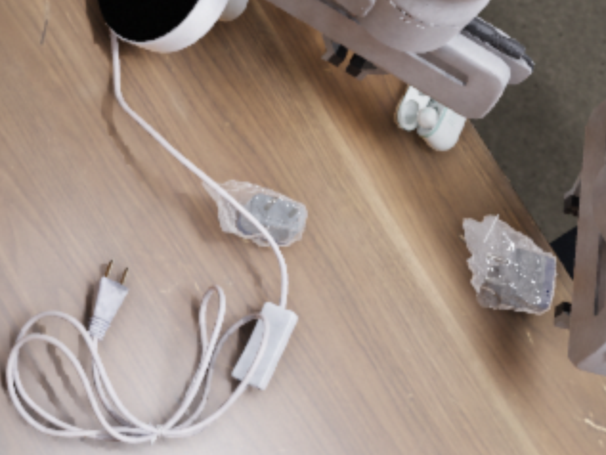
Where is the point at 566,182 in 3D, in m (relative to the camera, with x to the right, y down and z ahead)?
(0.394, -0.068, 2.292)

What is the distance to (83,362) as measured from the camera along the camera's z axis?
108.2cm

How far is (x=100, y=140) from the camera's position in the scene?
1137 millimetres

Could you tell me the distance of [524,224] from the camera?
1230 mm

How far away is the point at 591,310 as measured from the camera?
1.071 meters

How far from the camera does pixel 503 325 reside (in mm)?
1196

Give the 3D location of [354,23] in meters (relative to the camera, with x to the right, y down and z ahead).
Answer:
(0.036, -0.142, 1.062)

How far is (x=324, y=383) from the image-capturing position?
113.4cm

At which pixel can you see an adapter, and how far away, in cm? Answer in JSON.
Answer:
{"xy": [281, 218], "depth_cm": 110.8}

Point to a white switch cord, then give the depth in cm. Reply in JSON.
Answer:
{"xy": [272, 352], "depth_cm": 110.1}

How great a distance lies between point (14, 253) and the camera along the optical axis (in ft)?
3.575

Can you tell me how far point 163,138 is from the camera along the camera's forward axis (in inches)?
43.29
